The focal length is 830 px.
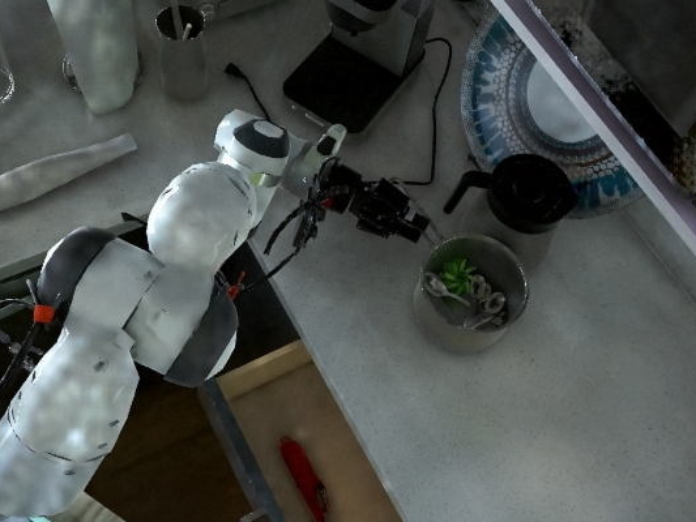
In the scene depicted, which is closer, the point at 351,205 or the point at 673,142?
the point at 673,142

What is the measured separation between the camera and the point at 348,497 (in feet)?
4.483

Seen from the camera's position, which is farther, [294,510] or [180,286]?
[294,510]

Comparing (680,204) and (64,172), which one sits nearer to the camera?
(680,204)

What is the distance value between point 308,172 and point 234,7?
49.6 cm

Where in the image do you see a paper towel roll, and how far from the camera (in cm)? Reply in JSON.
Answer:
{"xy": [92, 37], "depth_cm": 134.5}

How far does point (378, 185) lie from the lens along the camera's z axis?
1246 millimetres

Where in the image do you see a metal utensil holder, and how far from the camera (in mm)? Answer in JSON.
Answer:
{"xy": [191, 80], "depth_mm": 1448}

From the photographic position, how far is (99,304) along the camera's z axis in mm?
840

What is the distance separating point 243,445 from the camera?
1260 mm

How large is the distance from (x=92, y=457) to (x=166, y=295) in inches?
7.00

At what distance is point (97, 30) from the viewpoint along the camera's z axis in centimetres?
133.5

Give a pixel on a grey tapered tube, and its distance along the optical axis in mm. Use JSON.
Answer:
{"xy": [11, 195], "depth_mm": 1327}

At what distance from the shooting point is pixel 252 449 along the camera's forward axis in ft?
4.544

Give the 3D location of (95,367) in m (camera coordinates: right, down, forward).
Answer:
(-0.244, 0.103, 0.801)

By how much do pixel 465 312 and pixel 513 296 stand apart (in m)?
0.082

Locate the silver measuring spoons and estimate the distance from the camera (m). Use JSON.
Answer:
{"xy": [479, 291], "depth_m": 1.374}

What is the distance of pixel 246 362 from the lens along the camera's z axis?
6.510 ft

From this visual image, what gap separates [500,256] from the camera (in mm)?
1329

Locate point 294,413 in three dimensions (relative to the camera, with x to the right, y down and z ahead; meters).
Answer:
(-0.092, 0.262, 1.424)

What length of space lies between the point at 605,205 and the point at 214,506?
4.072 feet
